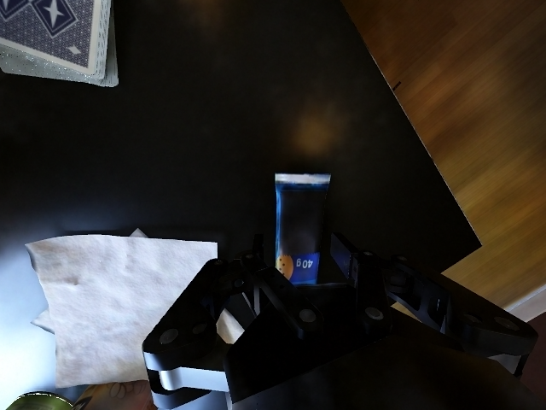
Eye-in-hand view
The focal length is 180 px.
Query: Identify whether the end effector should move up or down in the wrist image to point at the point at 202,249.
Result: Down
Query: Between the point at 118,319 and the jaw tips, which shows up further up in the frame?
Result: The jaw tips
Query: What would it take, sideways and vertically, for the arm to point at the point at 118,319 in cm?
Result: 18.1 cm to the left, 8.6 cm down
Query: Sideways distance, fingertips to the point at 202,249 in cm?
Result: 8.9 cm to the left
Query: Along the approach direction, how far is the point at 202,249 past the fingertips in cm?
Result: Roughly 0.6 cm
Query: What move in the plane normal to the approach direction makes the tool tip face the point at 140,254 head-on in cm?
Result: 14.8 cm to the left, 1.4 cm down
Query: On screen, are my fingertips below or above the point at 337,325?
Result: Above
